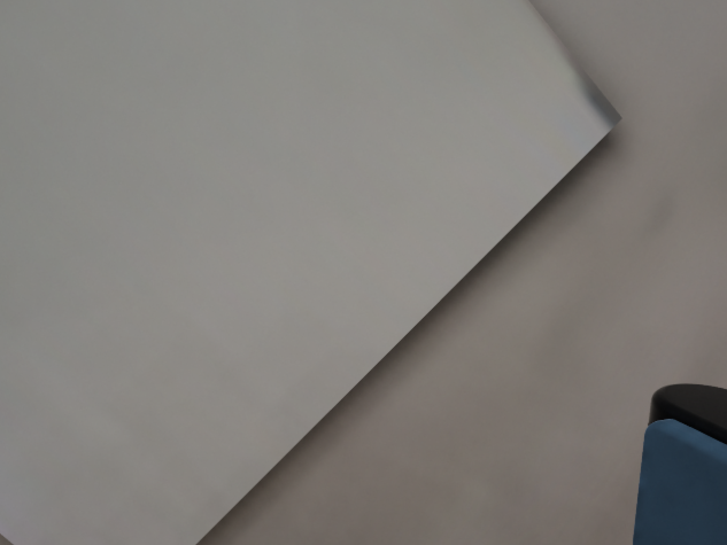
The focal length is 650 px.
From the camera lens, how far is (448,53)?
160 mm

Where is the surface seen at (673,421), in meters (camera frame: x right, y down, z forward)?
(0.041, 0.020, 0.086)

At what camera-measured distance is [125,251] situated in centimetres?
14.8

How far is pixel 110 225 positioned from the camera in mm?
147

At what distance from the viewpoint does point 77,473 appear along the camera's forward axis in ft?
0.488

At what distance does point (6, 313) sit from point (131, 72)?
0.196 feet

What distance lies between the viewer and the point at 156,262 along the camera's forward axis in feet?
0.491

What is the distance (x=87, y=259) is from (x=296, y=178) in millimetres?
50

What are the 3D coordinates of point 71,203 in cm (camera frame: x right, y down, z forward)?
(-6.4, -1.5, 14.5)

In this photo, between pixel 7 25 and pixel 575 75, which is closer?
pixel 7 25

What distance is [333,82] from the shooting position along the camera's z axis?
0.155m

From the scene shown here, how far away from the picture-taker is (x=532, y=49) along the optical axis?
0.164 meters

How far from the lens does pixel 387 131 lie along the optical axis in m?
0.158

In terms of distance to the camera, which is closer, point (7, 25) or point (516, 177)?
point (7, 25)

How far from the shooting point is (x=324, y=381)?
0.158 meters

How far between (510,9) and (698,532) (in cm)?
12.8

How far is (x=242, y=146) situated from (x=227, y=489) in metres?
0.081

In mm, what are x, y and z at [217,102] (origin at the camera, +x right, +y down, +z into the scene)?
(-33, -39, 150)

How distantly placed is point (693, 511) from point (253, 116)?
0.386 feet

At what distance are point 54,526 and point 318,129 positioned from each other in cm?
10.8
